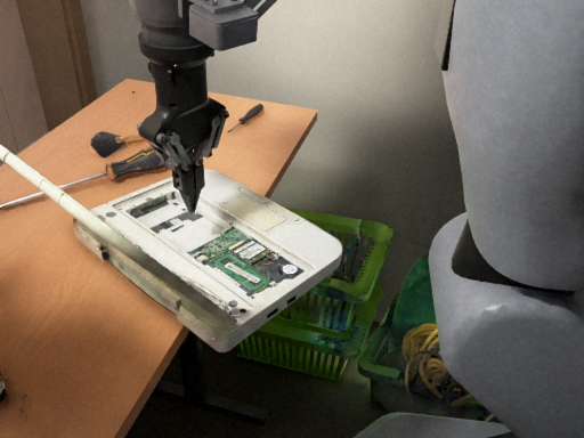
Tell me the distance from the viewpoint to the yellow coiled cord located at column 411, row 345.
1. 236.1 cm
2. 133.9 cm
2. 133.9 cm

The white laptop located at column 215, row 250: more than 90 cm from the lens or not?
1. Yes
2. No
2. No

What's the z-distance of the green plastic basket located at column 308, row 357 from the camera?
1. 154.6 cm
2. 294.0 cm
3. 559.1 cm
1. 154.6 cm

